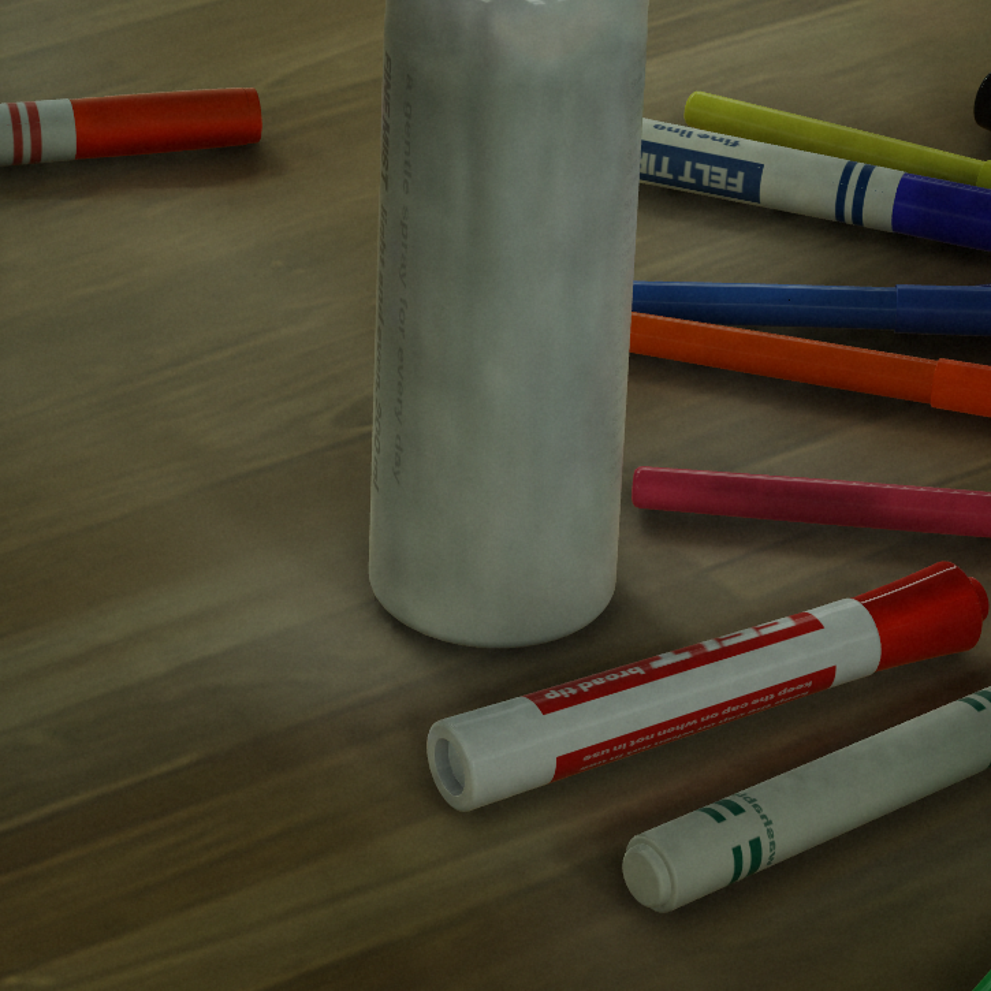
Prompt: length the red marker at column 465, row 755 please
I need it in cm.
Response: 9.3 cm

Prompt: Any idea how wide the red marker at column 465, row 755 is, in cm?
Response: 1.6 cm

